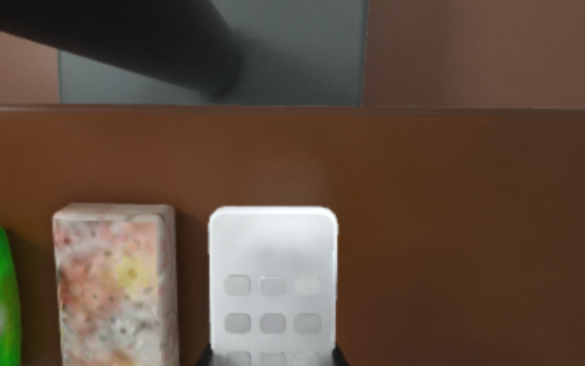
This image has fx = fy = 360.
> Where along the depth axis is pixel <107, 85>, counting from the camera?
0.651 m.
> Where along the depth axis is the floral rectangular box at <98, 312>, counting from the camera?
0.166 m.
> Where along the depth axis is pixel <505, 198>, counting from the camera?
0.173 m.
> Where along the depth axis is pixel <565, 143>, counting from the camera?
0.168 m.
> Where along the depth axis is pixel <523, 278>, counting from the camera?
0.179 m.
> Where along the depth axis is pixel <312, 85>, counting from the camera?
0.647 m.
